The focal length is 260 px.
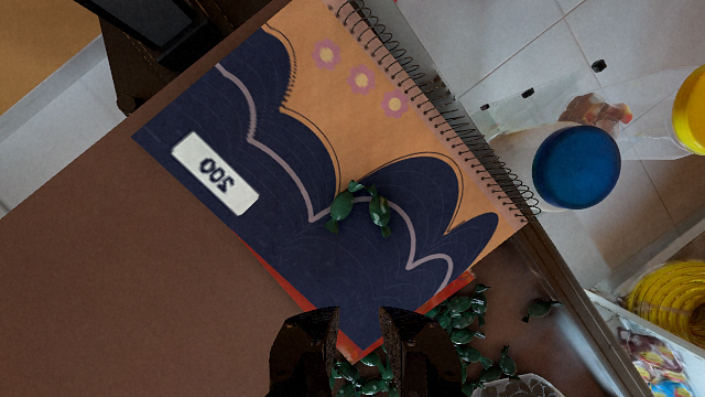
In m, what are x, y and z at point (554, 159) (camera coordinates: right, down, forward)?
(0.278, -0.054, 0.353)

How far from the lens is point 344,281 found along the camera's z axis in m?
0.23

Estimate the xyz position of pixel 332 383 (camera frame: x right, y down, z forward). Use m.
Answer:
(-0.023, 0.206, 0.286)

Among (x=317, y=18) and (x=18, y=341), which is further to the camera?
(x=18, y=341)

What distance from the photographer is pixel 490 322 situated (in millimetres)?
302

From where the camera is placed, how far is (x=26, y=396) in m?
0.27

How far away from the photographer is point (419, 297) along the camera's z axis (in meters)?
0.24

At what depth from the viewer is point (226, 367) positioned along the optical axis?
0.935 feet

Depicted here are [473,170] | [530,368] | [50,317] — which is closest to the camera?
[473,170]

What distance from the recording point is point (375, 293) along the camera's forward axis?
23.9 centimetres

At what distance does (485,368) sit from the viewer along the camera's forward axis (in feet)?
0.98

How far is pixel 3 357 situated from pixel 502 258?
1.773 feet

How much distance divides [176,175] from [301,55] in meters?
0.14

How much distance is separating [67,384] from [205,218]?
23.6 centimetres

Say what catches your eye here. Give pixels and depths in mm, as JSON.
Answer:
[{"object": "blue lid", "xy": [576, 172], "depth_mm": 358}, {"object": "spiral notebook", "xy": [283, 158], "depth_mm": 215}, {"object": "green candy", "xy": [337, 210], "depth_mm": 213}]

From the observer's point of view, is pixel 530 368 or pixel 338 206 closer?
pixel 338 206

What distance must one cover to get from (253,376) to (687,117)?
60.9 centimetres

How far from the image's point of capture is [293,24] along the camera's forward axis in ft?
0.66
